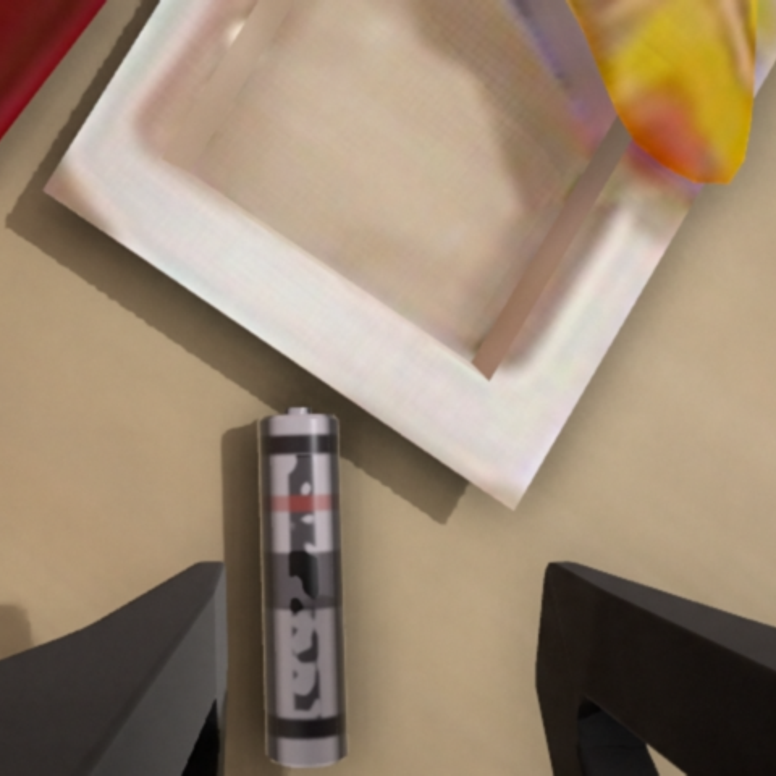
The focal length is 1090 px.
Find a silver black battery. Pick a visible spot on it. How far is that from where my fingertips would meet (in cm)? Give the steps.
Where the fingertips would meet: pixel (383, 621), depth ≈ 10.8 cm
Silver black battery: pixel (309, 700), depth ≈ 13.2 cm
Forward = object depth - fingertip depth = 13.2 - 10.8 = 2.4 cm
Right of the fingertips ≈ -0.7 cm
Down from the fingertips ≈ 1.5 cm
Distance = √(forward² + right² + down²) = √(2.4² + (-0.7)² + 1.5²) = 2.9 cm
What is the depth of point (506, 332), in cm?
13.9
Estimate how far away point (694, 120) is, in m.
0.135
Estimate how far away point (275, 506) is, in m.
0.135
